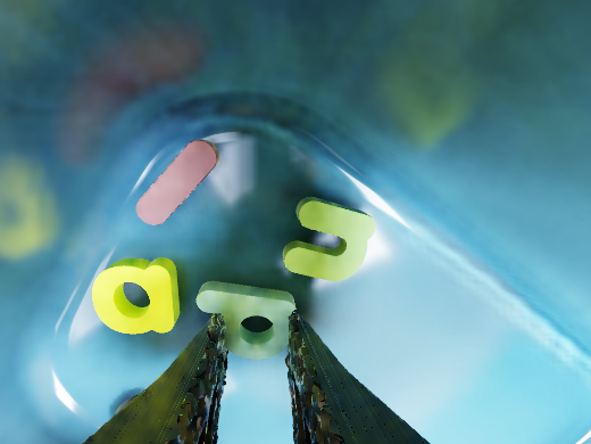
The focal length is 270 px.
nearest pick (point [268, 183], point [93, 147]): point [93, 147]
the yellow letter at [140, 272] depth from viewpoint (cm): 7.7
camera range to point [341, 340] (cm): 10.1
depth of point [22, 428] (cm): 7.9
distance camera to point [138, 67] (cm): 4.5
